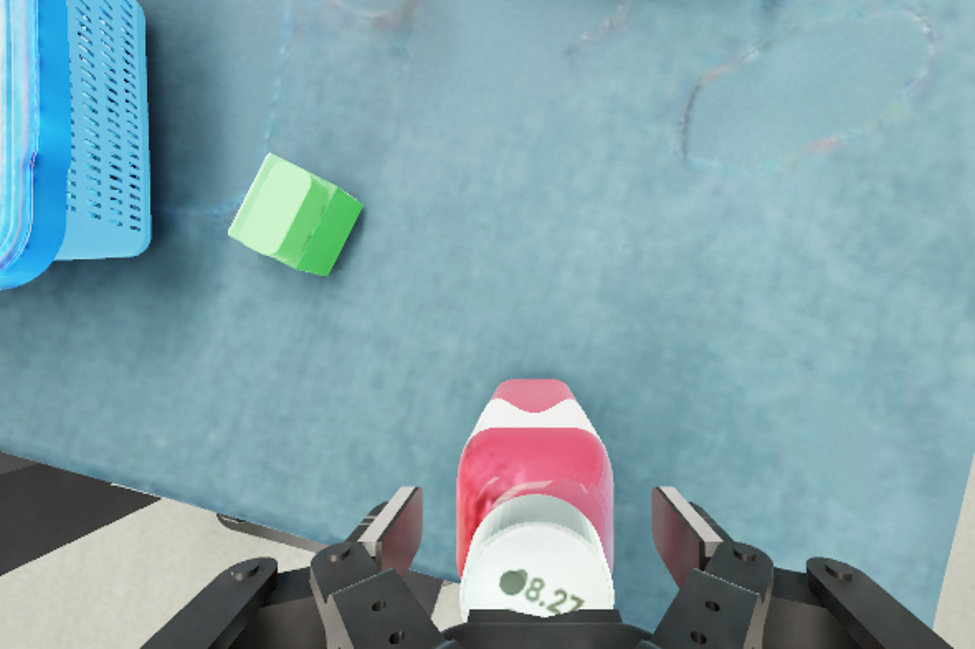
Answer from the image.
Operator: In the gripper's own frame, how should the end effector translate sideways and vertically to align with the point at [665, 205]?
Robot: 10.2 centimetres right / 16.3 centimetres up
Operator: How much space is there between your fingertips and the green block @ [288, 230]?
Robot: 21.3 centimetres
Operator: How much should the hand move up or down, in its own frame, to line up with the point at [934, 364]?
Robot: 4.1 centimetres up
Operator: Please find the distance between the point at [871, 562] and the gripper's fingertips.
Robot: 31.0 centimetres
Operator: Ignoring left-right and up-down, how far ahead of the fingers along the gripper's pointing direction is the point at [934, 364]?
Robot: 13.3 centimetres
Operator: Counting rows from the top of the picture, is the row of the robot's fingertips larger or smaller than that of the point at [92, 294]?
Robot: Larger
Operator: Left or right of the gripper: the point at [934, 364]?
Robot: Right
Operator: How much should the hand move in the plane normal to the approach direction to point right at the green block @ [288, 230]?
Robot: 15.1 centimetres left / 12.9 centimetres up
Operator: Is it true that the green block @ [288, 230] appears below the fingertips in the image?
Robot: No
